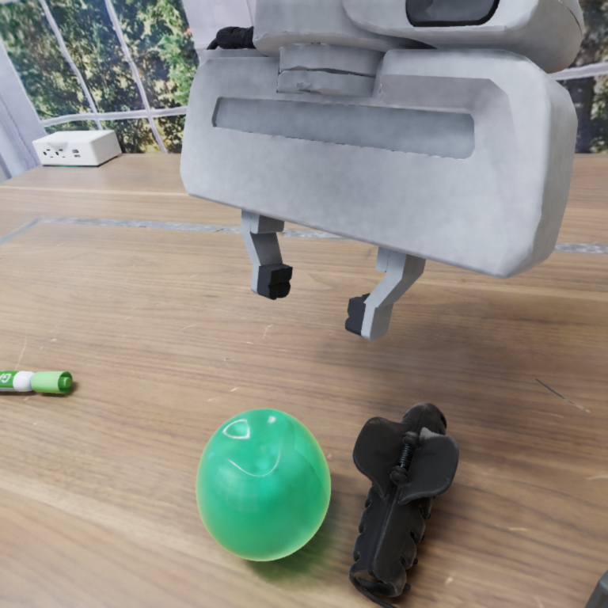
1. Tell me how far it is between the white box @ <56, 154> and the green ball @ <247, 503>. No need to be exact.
Approx. 87 cm
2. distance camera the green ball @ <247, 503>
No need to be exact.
Approx. 20 cm
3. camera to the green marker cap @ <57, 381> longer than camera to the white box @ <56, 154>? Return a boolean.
False
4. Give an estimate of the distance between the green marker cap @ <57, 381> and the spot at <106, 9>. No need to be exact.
Approx. 65 cm
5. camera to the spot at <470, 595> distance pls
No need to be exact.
Approx. 22 cm
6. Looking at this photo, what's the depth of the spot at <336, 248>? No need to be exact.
Approx. 50 cm
